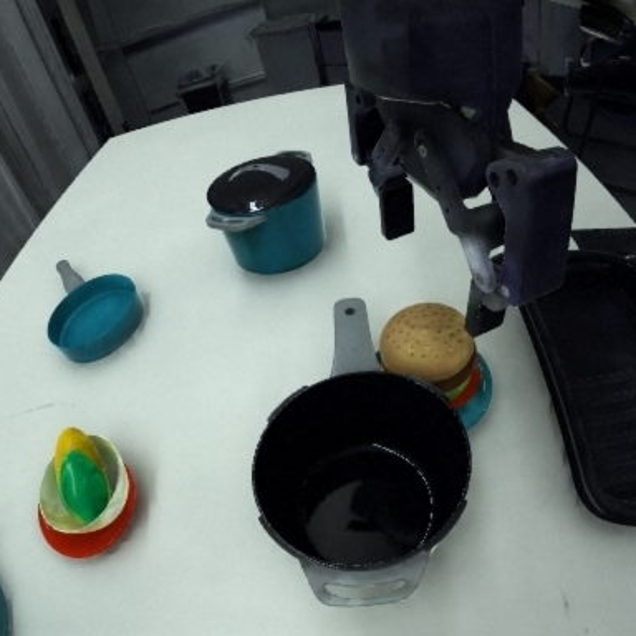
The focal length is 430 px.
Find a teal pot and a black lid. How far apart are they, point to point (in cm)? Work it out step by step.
Teal pot: pixel (262, 244), depth ~ 41.2 cm
Black lid: pixel (249, 194), depth ~ 39.5 cm
Offset in the image plane ~ 4.7 cm
Depth offset = 41.2 - 39.5 = 1.7 cm
Total distance = sqrt(offset in the image plane**2 + depth offset**2) = sqrt(4.7**2 + 1.7**2) = 5.0 cm
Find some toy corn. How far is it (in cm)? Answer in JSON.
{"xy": [73, 454], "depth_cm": 27.3}
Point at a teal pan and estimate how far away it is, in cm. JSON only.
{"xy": [118, 312], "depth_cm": 46.3}
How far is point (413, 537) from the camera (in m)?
0.237
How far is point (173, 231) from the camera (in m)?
0.560
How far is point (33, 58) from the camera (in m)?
1.061
